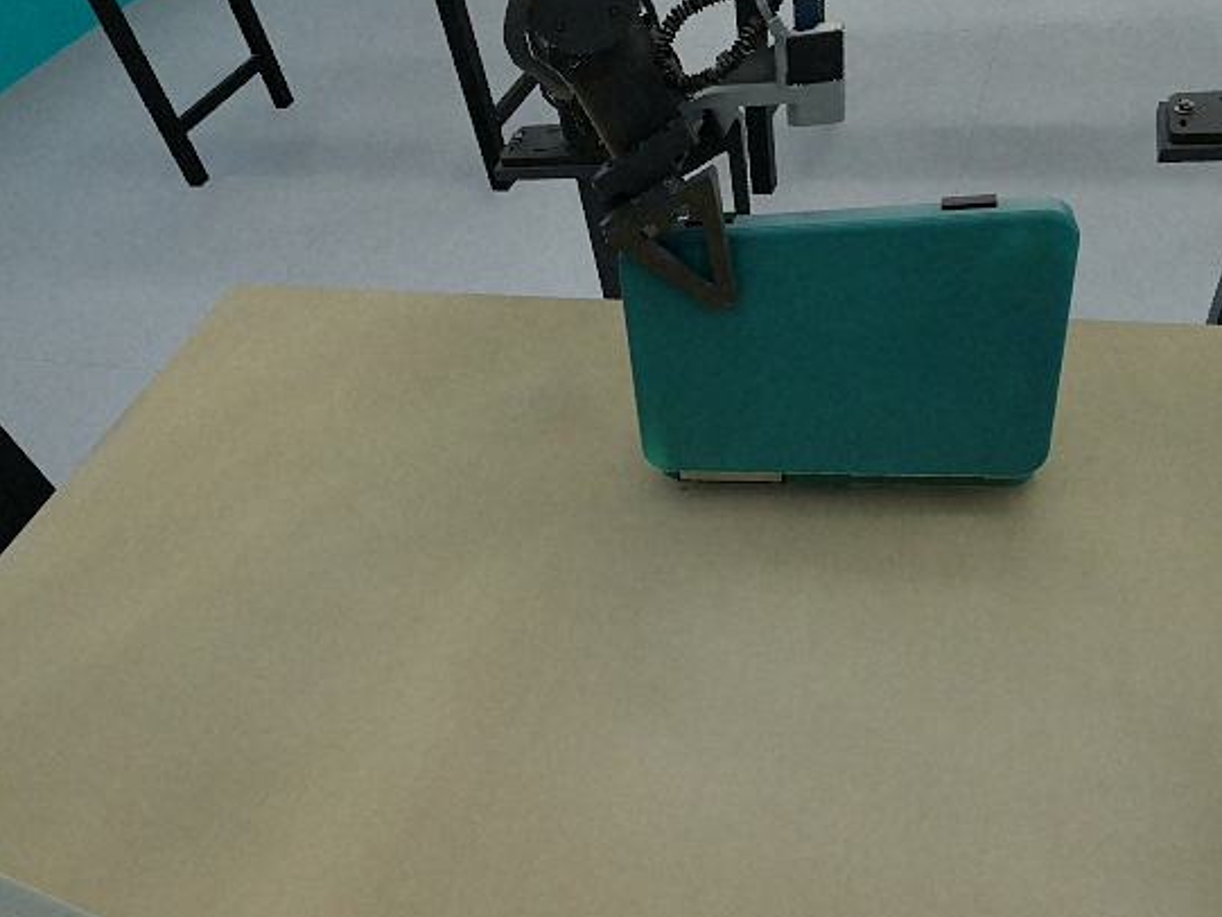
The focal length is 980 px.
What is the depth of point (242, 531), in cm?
77.0
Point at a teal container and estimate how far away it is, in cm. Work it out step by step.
Position in the image: (963, 369)
Endpoints: (628, 341), (1066, 341)
Size in the image = 1066 - 628 = 438 px
Real size ≈ 24.7 cm
Depth = focal length × real size / size in the image = 980 × 24.7 / 438 = 55.3 cm
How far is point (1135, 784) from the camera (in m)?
0.493
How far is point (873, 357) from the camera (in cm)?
57.1
